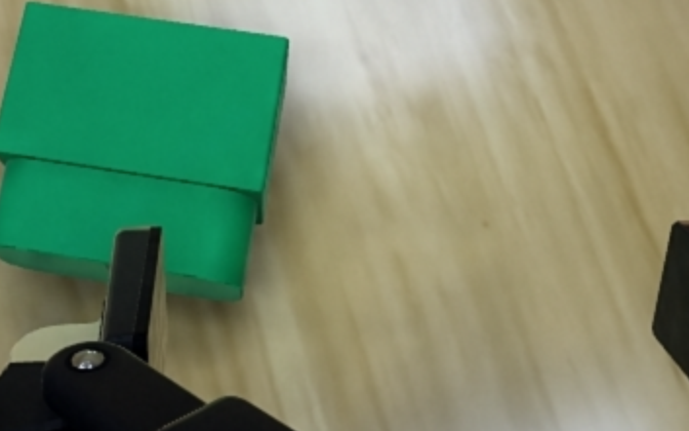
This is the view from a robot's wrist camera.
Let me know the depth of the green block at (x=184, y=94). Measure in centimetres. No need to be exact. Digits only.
21
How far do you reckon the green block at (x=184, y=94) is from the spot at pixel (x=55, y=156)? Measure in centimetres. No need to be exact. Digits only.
3
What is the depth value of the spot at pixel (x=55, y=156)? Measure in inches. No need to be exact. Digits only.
8
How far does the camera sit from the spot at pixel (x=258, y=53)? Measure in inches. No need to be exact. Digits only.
8
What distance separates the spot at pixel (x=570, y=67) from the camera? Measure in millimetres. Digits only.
253
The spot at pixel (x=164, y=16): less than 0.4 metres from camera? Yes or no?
yes
